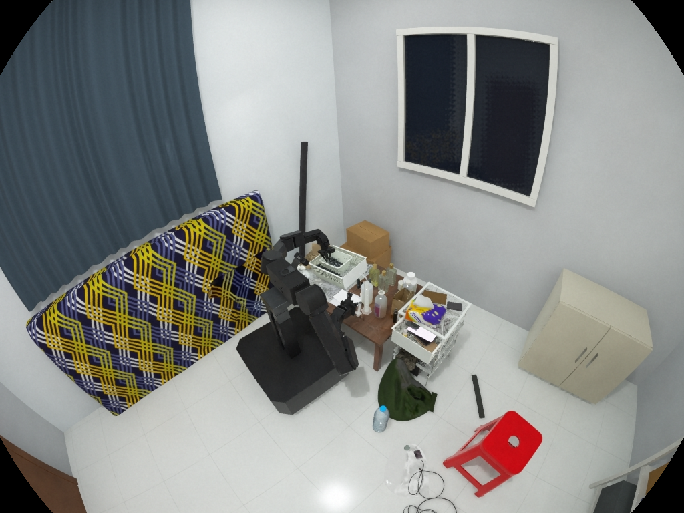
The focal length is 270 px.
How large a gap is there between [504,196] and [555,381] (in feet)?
4.594

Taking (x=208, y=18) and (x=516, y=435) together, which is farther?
(x=208, y=18)

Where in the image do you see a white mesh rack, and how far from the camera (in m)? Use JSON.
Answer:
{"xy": [419, 353], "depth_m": 1.343}

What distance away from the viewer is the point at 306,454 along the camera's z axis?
4.165 ft

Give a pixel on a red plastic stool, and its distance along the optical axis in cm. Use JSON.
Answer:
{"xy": [516, 425], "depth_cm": 89.4}

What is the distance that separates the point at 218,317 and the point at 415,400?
60.51 inches

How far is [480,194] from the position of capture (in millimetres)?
1684

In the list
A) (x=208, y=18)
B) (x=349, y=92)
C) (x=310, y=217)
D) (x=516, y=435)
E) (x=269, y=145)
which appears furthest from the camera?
(x=310, y=217)

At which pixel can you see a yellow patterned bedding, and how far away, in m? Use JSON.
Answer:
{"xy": [182, 288], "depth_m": 1.562}

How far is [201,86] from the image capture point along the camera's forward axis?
4.205ft

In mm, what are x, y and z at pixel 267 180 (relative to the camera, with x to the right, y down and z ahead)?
(-584, -599, 1976)

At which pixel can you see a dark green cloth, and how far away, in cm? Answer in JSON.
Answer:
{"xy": [400, 393], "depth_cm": 147.9}

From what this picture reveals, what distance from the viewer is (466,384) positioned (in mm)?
1564

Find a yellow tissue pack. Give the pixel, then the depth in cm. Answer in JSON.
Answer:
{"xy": [433, 312], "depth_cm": 132.9}

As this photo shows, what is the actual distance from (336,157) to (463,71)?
1.430 m

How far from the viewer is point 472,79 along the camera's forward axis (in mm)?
1275

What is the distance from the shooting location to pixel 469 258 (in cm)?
199.5

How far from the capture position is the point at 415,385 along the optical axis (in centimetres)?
151.7

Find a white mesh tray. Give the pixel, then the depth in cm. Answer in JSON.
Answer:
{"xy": [346, 281], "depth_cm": 183.8}

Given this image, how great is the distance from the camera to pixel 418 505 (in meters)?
0.957

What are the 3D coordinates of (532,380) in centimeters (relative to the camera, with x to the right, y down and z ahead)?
(141.3, 91.8, 147.1)

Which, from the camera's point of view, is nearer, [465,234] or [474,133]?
[474,133]

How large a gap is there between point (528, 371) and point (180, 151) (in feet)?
9.204
